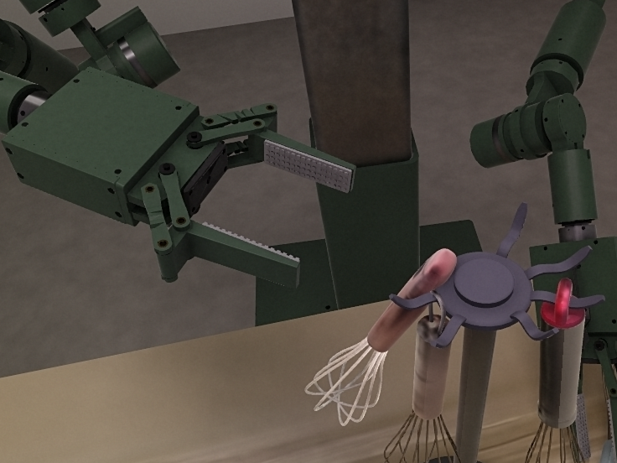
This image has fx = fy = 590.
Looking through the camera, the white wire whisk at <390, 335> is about 0.4 metres away.
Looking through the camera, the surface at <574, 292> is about 0.6 metres away.
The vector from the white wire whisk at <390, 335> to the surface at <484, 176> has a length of 1.8 metres.
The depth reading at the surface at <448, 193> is 2.0 metres.
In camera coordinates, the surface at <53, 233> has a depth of 2.1 metres.
